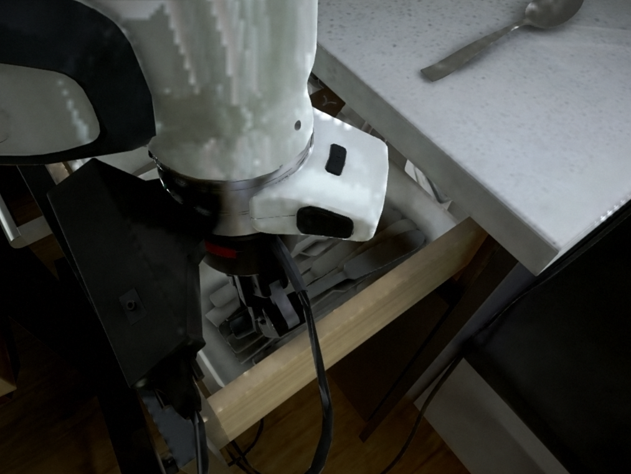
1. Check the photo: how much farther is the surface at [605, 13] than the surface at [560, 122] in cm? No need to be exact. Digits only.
9
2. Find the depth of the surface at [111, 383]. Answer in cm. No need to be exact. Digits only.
101
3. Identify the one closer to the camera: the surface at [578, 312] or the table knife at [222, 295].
table knife at [222, 295]
